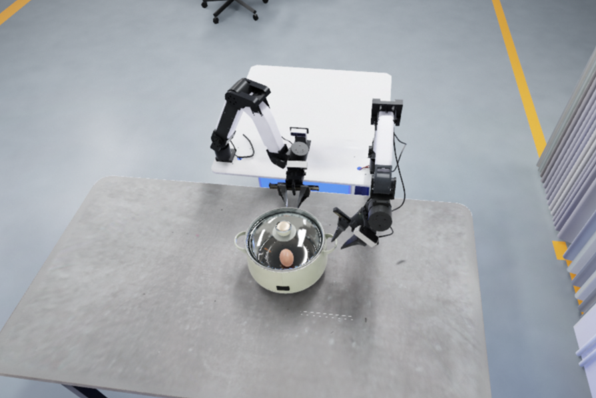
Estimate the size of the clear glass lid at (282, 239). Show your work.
True span ≈ 23.5 cm
Endpoints: (244, 239), (324, 239)
Span in the image = 324 − 244 = 80 px
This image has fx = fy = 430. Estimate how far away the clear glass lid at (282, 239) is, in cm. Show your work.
Distance from the camera = focal length × true span / span in the image = 430 × 23.5 / 80 = 126.3 cm
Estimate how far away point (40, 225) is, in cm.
246.4
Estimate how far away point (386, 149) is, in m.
1.138
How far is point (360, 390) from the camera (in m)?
1.119
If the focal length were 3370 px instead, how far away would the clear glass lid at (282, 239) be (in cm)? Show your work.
Distance from the camera = focal length × true span / span in the image = 3370 × 23.5 / 80 = 989.9 cm
